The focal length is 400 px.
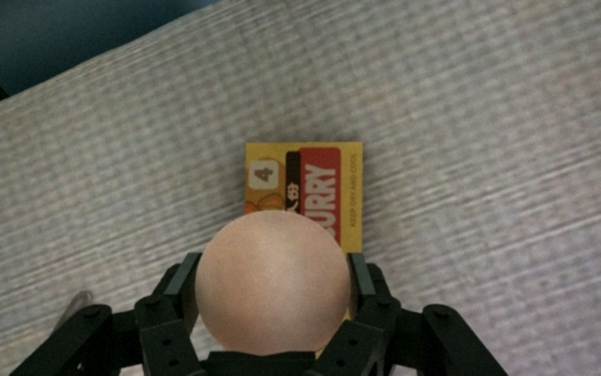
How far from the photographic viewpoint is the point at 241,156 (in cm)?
26.3

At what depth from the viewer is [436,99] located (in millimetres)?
248

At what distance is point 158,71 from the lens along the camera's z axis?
0.896 feet

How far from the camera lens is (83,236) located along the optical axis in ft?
0.906

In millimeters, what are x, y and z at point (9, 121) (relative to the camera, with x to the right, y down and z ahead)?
(-206, -47, 287)

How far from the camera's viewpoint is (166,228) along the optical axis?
0.268 m

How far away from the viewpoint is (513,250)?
0.783 feet

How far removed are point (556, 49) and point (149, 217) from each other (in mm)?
274

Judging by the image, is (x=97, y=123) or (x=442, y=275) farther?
(x=97, y=123)

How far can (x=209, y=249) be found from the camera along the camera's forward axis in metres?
0.159

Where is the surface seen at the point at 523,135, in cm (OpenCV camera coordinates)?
(13.2, -3.1, 24.0)

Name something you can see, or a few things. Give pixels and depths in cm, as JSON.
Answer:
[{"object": "light brown egg", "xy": [300, 300], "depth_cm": 14.2}]

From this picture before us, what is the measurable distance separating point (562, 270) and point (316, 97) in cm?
17.8

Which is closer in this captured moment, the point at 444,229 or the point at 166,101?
the point at 444,229

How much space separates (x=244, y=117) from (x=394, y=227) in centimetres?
11.9

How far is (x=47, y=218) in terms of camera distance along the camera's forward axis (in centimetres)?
28.0

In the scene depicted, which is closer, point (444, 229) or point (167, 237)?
point (444, 229)

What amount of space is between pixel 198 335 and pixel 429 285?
150mm
